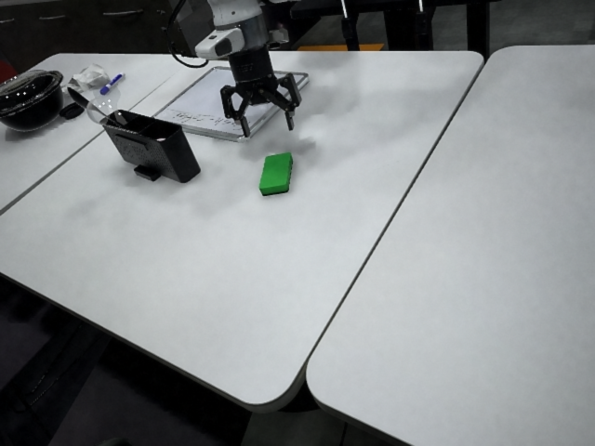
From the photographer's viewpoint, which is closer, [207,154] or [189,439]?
[189,439]

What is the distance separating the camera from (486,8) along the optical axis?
1.947 meters

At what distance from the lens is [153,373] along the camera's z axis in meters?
1.003

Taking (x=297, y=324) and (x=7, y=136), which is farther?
(x=7, y=136)

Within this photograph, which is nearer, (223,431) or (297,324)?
(297,324)

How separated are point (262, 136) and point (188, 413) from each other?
0.600 meters

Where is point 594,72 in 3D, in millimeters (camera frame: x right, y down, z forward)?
(571, -288, 901)

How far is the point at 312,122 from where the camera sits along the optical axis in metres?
1.042

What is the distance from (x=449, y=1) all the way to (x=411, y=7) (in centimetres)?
9.5

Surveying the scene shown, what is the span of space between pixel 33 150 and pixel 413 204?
3.697 ft

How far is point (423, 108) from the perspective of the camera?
0.962 meters

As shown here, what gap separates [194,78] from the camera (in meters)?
1.400

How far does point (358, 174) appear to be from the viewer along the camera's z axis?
0.869 meters

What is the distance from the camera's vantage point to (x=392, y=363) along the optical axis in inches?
22.86

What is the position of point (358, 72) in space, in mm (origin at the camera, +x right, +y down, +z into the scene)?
(149, -370, 1148)

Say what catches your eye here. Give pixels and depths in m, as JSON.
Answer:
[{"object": "clear ladle", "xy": [94, 112], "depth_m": 0.891}, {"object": "black basket", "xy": [176, 148], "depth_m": 0.956}, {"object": "black bowl", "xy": [28, 103], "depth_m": 1.356}, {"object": "green eraser", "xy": [271, 182], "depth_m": 0.890}, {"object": "small black lid", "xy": [74, 112], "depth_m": 1.426}]

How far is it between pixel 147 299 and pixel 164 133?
410mm

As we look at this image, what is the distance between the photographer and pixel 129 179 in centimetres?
108.4
